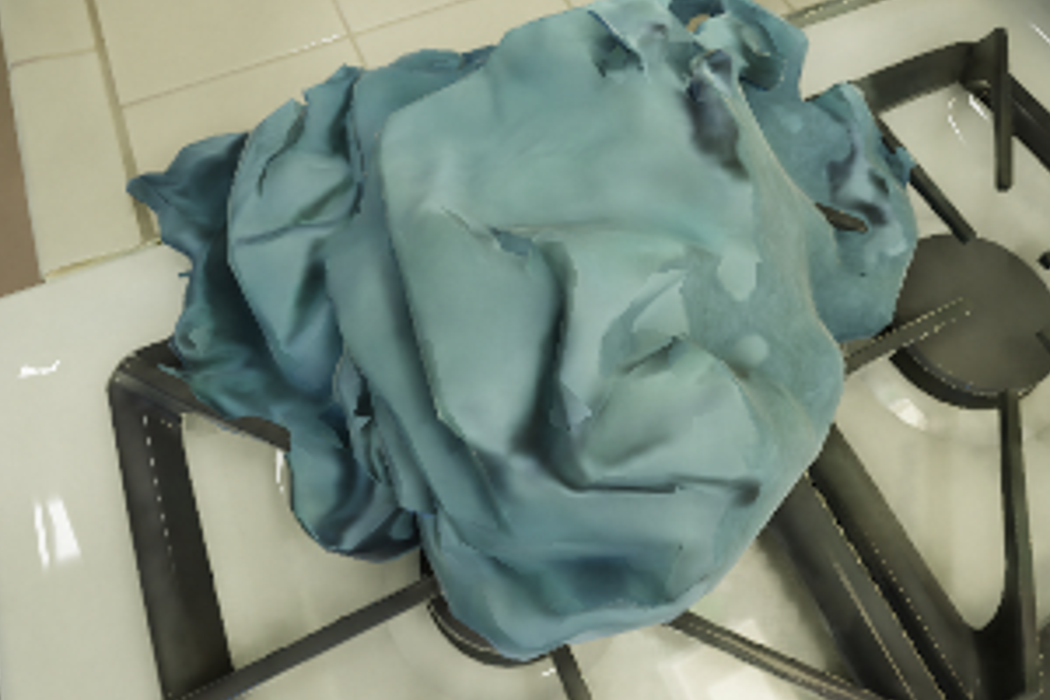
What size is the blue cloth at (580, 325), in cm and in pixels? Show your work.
Actual span ≈ 27.5 cm
Endpoints: (221, 416), (916, 240)
Apparent span = √((916 − 221)² + (416 − 240)²) = 717 px
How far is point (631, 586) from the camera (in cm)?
17.9
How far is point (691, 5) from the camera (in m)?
0.308
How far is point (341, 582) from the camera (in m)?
0.255
